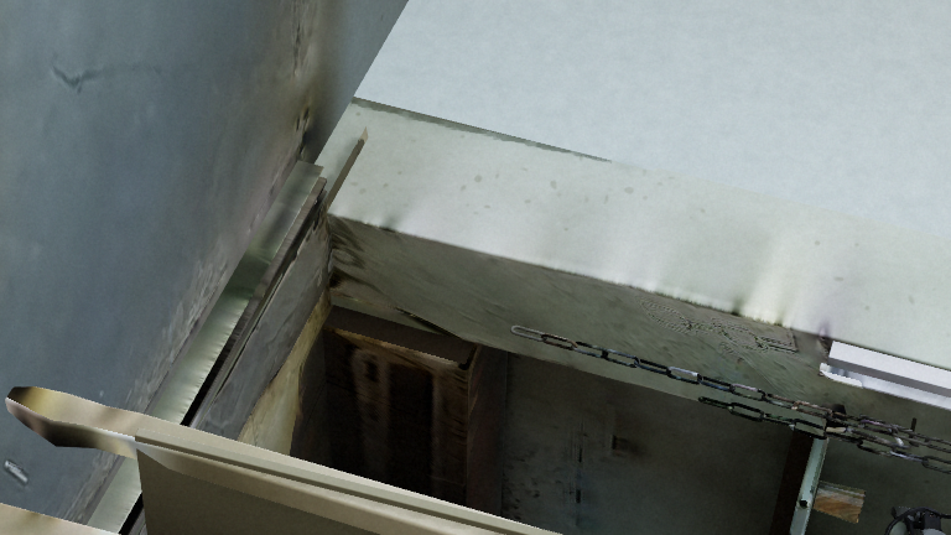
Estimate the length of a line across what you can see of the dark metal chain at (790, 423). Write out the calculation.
Actual span ≈ 31.3 cm
Opposite edges: (698, 398), (928, 461)
Span in the image = sqrt((928 - 698)^2 + (461 - 398)^2) = 238 px
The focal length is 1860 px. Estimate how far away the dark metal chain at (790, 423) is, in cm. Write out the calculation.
Depth = focal length * actual span / span in the image = 1860 * 31.3 / 238 = 244.6 cm
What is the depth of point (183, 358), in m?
2.329
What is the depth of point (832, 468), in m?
2.876
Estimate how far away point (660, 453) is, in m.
2.994
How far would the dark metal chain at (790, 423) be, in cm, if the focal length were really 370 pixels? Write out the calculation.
Depth = focal length * actual span / span in the image = 370 * 31.3 / 238 = 48.7 cm
